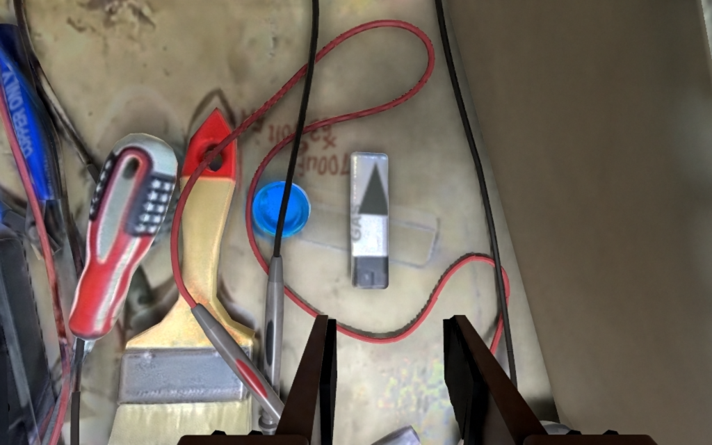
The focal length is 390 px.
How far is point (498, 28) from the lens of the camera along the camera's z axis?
0.531 feet

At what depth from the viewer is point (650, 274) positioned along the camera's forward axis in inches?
4.64

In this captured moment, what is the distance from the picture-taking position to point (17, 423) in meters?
0.237

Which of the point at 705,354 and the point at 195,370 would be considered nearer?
the point at 705,354

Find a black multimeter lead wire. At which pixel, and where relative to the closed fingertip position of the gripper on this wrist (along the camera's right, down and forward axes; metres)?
(441, 26), offset (0.033, -0.151, 0.062)

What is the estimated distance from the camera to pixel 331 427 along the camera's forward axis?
4.42 inches

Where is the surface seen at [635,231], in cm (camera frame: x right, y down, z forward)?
(8.5, 0.3, 11.9)

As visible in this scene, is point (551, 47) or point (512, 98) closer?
point (551, 47)

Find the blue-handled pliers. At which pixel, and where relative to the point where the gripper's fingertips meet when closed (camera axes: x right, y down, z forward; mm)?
(47, 187), offset (-181, -66, 67)

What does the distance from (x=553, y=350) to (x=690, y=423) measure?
0.313 ft

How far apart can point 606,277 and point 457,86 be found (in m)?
0.122

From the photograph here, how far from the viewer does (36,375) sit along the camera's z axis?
229mm

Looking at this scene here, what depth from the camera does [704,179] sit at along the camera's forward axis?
0.294ft

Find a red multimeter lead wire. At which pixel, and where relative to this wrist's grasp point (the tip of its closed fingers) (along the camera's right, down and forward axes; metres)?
[214,151], offset (-0.087, -0.084, 0.059)

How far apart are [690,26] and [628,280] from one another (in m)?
0.080

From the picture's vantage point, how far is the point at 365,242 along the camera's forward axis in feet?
0.710

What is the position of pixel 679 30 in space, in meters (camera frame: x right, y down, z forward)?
(0.070, -0.041, 0.084)

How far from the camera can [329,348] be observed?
12.3cm

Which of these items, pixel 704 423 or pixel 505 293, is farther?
pixel 505 293

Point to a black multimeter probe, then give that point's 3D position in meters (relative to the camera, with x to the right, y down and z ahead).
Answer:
[272,375], at (-0.049, 0.090, 0.227)

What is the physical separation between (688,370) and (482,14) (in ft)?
0.502
